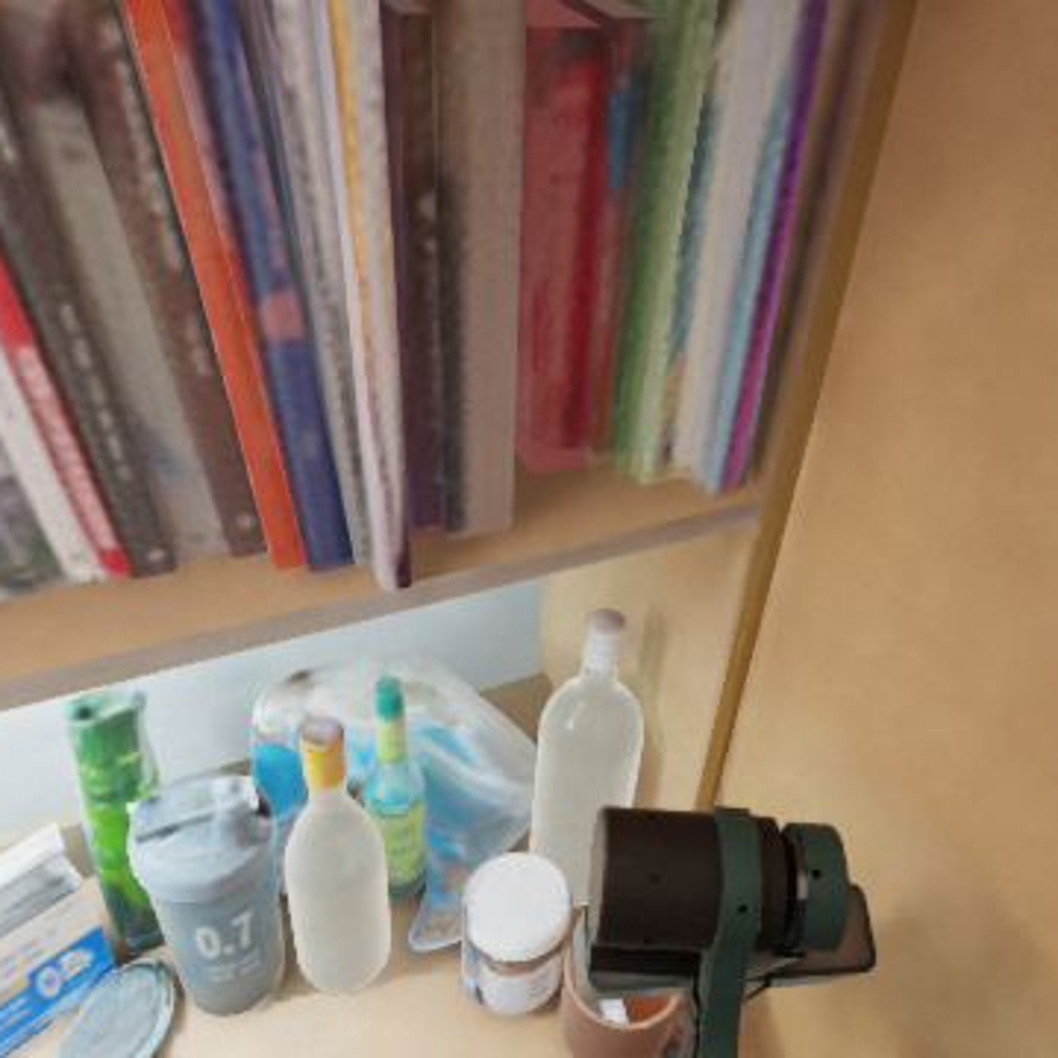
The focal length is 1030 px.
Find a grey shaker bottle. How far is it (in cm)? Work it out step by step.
Location: (233, 944)
Edges: (150, 898), (278, 889)
Apparent size = √((278 − 150)² + (898 − 889)²) = 128 px
True size ≈ 8.8 cm
Distance = focal length × true size ÷ apparent size = 1030 × 8.8 ÷ 128 = 70.8 cm
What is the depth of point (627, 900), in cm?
38.8
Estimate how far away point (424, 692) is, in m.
0.818
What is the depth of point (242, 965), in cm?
76.2
